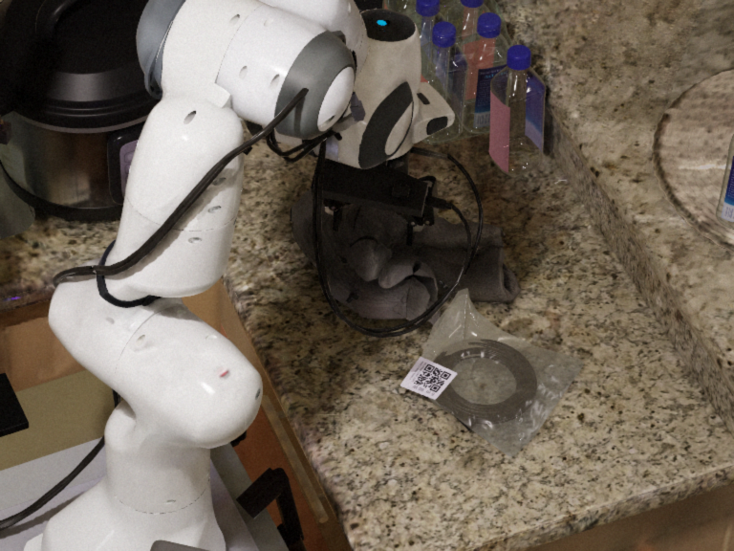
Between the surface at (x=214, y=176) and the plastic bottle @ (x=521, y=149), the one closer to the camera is the surface at (x=214, y=176).
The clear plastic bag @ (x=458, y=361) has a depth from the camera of 9.5 feet.
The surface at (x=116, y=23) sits 9.6 feet from the camera.
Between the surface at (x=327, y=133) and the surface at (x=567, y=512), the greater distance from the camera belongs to the surface at (x=567, y=512).
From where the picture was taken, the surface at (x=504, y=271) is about 9.8 feet away.
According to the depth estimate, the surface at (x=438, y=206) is 9.0 feet from the camera.
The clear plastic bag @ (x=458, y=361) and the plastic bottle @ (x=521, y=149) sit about 1.1 feet from each other.
